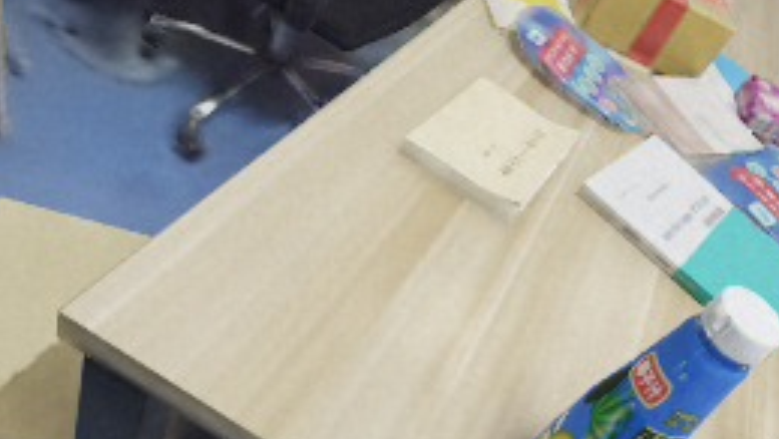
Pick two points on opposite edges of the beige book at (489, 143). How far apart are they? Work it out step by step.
True span ≈ 13.8 cm
Endpoints: (439, 109), (545, 180)
Apparent span = sqrt((545 - 439)^2 + (180 - 109)^2) = 128 px
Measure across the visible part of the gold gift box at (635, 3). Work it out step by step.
True span ≈ 23.4 cm
Endpoints: (575, 2), (727, 7)
Apparent span = sqrt((727 - 575)^2 + (7 - 2)^2) = 152 px
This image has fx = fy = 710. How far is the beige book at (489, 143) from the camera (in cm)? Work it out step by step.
Distance from the camera = focal length * true span / apparent span = 710 * 13.8 / 128 = 76.5 cm
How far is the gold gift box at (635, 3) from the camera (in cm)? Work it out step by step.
Distance from the camera = focal length * true span / apparent span = 710 * 23.4 / 152 = 109.3 cm
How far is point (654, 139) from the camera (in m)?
0.922
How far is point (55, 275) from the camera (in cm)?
79.8
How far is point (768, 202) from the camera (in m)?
0.928
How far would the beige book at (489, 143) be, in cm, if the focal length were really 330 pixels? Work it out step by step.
Distance from the camera = focal length * true span / apparent span = 330 * 13.8 / 128 = 35.6 cm
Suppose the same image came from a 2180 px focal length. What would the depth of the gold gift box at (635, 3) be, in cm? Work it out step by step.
Distance from the camera = focal length * true span / apparent span = 2180 * 23.4 / 152 = 335.6 cm
